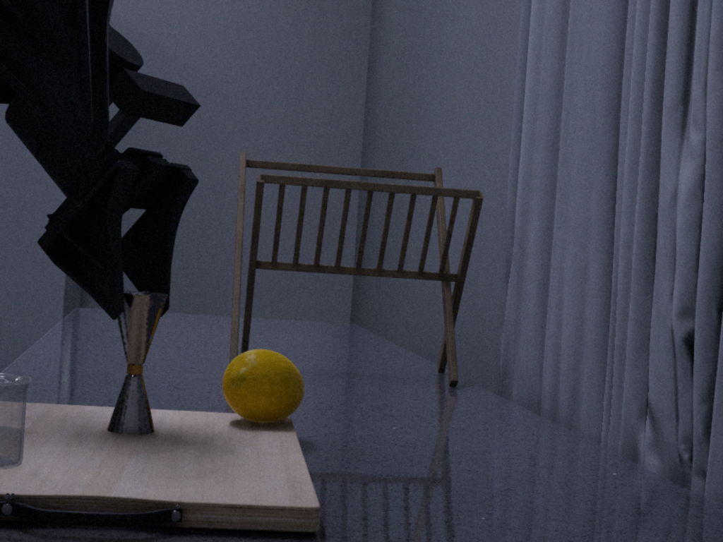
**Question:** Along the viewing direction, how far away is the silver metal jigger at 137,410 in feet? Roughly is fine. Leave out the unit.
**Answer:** 3

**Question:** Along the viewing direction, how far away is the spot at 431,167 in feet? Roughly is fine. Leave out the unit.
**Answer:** 9

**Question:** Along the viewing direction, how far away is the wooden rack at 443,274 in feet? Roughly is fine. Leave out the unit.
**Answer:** 5

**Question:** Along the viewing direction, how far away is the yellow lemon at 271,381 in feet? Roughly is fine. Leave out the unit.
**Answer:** 3

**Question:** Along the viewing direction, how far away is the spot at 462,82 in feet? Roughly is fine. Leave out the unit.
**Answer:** 8

